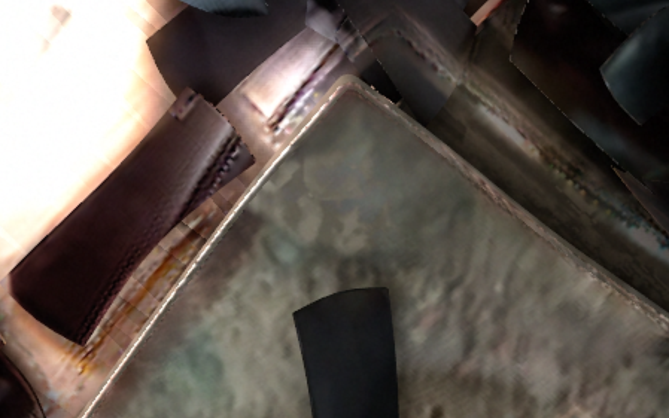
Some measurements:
**The spot at pixel (x=467, y=194) — depth?**
Roughly 17.8 centimeters.

**In this image, is the spot at pixel (x=194, y=14) over 50 centimeters away from the camera? True or false?**
False.

**Can you estimate how far the spot at pixel (x=288, y=228) is from the spot at pixel (x=632, y=54)?**
Roughly 6.8 centimeters.

**I want to know how far the spot at pixel (x=288, y=228) is from the camera.**
Roughly 17.9 centimeters.

**distance from camera to the spot at pixel (x=632, y=54)?**
Roughly 17.2 centimeters.

